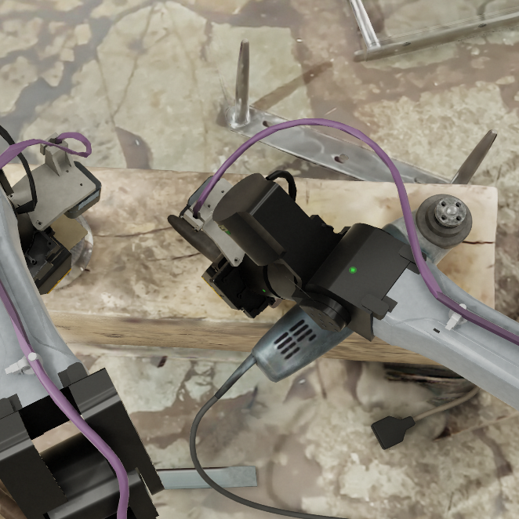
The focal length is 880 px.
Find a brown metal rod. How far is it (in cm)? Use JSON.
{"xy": [15, 511], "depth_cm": 104.5}
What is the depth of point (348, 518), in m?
1.036
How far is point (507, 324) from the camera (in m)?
0.650
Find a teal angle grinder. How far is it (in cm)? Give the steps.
Pixel: (303, 342)
Opposite edges: (263, 335), (292, 374)
Size in the image = √((292 - 263)² + (374 - 335)²) = 49 px
True size ≈ 4.9 cm
Distance = focal length · true size / size in the image = 880 · 4.9 / 49 = 88.0 cm
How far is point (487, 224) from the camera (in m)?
0.990
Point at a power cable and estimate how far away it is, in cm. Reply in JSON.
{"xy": [389, 434], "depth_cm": 105.1}
